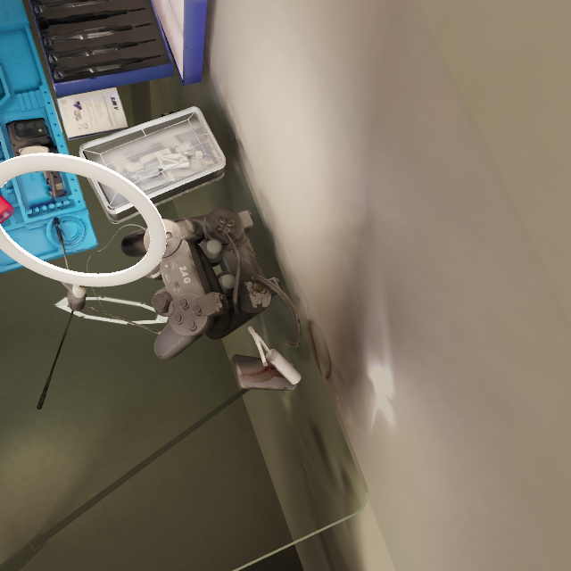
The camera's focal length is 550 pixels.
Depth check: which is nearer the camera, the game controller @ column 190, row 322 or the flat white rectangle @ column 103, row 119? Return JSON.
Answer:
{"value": "game controller"}
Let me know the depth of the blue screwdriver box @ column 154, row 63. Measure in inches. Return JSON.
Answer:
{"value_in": 28}
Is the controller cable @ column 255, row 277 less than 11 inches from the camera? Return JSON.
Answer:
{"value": false}
